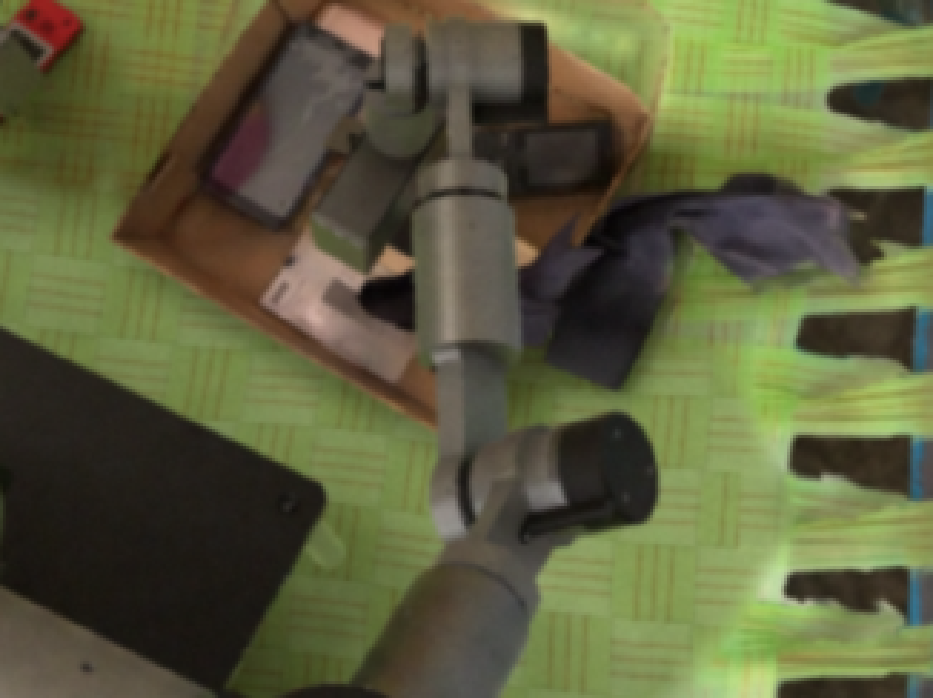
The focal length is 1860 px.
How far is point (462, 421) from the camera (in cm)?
103.5
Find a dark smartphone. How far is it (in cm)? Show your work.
Pixel: (287, 147)
Endpoints: (237, 209), (344, 40)
Size in the image = √((344 - 237)² + (209 - 40)²) = 200 px
Actual size ≈ 15.8 cm
Depth = focal length · actual size / size in the image = 1860 · 15.8 / 200 = 146.9 cm
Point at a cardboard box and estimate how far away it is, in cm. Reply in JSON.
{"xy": [196, 258], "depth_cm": 143.5}
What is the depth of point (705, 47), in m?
1.51
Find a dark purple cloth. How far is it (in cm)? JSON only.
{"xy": [745, 218], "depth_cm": 141.8}
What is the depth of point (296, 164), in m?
1.45
